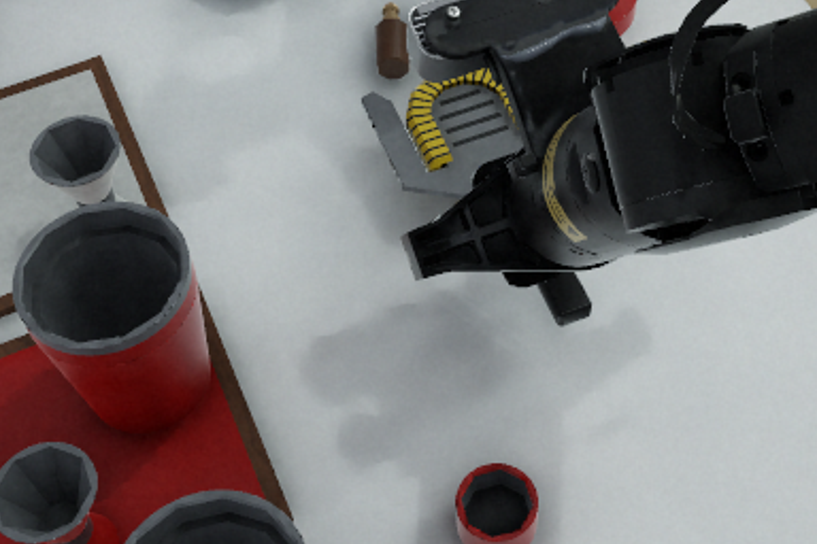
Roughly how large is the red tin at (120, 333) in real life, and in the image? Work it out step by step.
Actual size ~ 10.7 cm
Endpoints: (78, 208), (153, 431)
Apparent size = sqrt((153 - 78)**2 + (431 - 208)**2) = 235 px
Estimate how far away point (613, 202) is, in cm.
41.6
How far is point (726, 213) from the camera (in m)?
0.371
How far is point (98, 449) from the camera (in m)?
0.579
